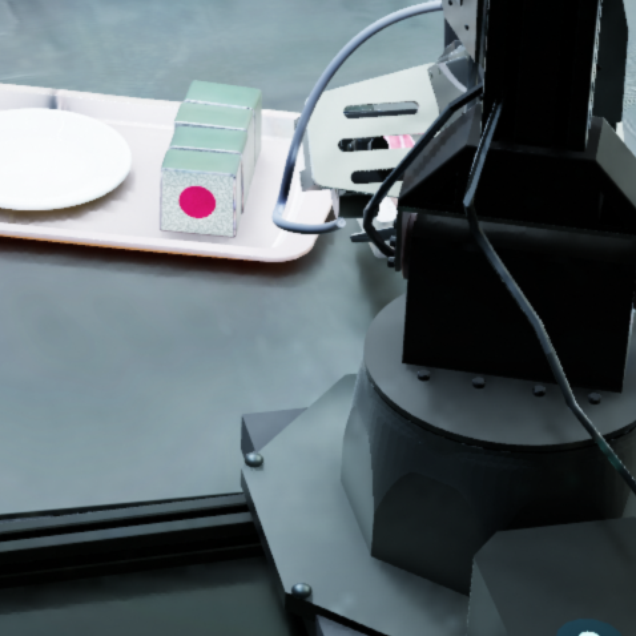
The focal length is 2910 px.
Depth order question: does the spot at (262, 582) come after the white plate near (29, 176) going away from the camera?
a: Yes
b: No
b: No
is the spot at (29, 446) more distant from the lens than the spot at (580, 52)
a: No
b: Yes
b: Yes
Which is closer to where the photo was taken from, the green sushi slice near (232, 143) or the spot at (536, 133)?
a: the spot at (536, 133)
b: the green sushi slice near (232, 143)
a: the spot at (536, 133)
